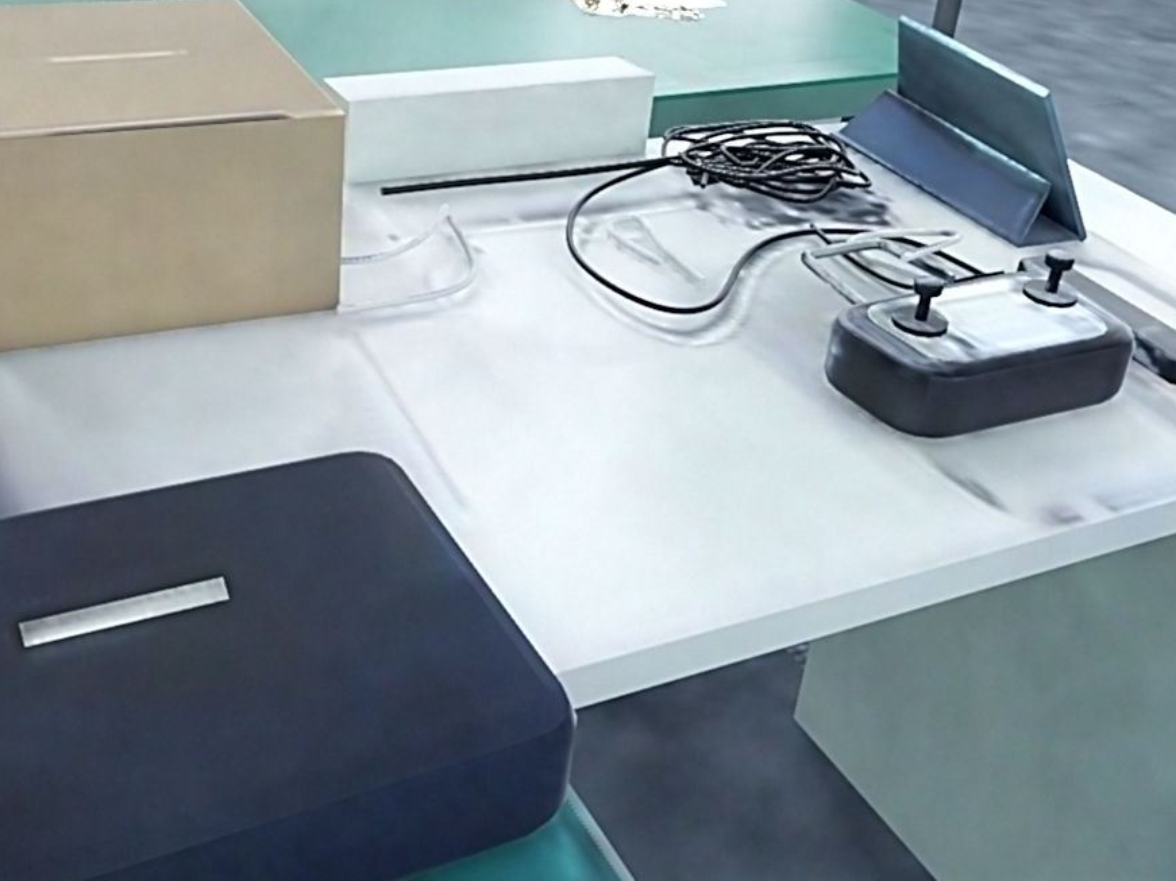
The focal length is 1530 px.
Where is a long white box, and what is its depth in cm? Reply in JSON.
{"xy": [560, 118], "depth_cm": 119.3}
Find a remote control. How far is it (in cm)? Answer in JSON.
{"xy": [1078, 350], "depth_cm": 90.5}
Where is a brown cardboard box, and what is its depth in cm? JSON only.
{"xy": [209, 149], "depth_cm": 87.0}
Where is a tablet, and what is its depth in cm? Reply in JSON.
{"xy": [944, 138], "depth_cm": 123.3}
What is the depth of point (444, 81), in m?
1.157
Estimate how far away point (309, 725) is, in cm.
55.3
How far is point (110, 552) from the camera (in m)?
0.630
